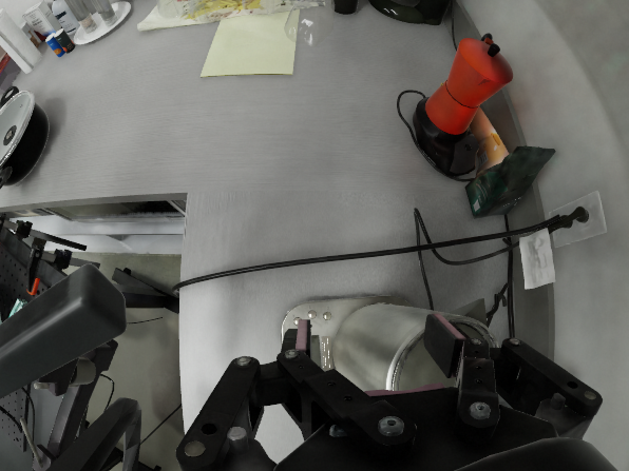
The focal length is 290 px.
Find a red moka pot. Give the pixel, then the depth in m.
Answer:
(450, 108), 0.456 m

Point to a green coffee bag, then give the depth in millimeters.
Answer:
[512,174], 416 millimeters

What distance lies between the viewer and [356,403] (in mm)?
74

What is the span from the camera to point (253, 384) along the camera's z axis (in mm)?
93

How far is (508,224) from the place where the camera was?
516 mm

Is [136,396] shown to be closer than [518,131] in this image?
No

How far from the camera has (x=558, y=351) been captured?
14.19 inches

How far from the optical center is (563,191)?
14.84 inches

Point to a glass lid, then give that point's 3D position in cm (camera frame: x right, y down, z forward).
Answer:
(15, 112), at (-78.8, -33.5, 43.5)

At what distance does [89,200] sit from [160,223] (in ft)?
1.32

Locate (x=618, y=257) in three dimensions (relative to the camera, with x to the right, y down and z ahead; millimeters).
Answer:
(436, 28, 257)

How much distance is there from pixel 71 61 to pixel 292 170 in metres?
0.85

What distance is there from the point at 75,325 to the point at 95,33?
1.07 metres

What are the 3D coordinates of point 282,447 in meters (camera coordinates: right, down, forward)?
(-0.053, 0.360, 0.407)

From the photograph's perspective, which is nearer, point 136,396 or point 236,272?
point 236,272

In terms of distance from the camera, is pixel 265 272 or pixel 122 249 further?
pixel 122 249

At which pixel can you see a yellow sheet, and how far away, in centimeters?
[231, 48], 58.8 centimeters

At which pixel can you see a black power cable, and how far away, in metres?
(520,231), 0.373 metres

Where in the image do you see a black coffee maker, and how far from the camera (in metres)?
(427, 14), 0.631 metres

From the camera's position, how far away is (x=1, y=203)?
469 mm

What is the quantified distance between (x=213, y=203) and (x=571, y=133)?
642 millimetres

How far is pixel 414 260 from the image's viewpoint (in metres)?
0.49

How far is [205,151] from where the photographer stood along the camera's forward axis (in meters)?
0.52
